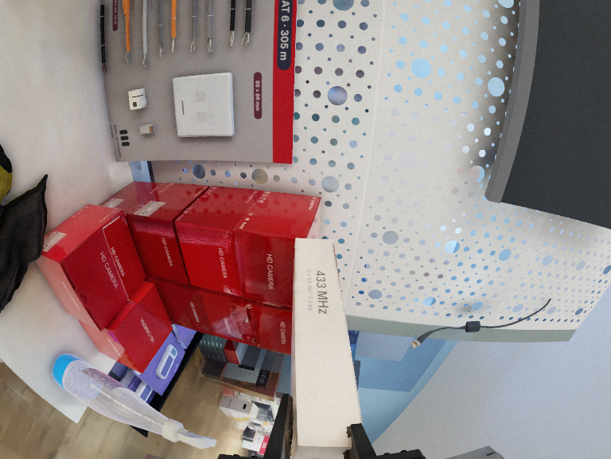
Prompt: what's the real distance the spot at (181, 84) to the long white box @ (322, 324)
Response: It comes to 33.4 centimeters.

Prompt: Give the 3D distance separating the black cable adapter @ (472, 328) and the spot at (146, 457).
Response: It comes to 48.2 centimeters.

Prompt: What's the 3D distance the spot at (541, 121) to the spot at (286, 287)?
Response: About 37.2 centimeters apart.

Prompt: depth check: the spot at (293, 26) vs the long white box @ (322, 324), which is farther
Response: The spot at (293, 26) is farther.

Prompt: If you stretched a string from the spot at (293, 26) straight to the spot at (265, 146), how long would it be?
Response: Somewhere around 16.0 centimeters.

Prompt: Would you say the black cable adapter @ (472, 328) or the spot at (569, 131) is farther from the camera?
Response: It's the black cable adapter @ (472, 328).

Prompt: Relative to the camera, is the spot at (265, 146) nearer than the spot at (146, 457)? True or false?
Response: false

